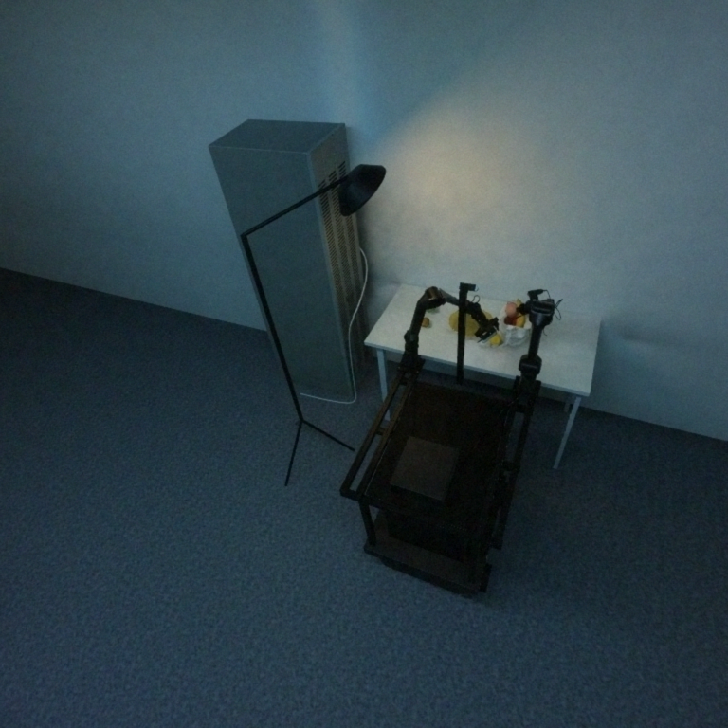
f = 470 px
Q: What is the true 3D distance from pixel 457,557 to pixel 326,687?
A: 2.8 feet
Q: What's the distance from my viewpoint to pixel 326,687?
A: 7.1 feet
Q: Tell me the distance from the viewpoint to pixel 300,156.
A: 7.2 feet
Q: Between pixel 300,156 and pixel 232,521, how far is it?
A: 6.8 feet
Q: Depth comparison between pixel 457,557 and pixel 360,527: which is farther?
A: Pixel 360,527
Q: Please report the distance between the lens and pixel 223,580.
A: 8.4 feet
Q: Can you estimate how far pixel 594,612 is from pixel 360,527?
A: 4.1 feet
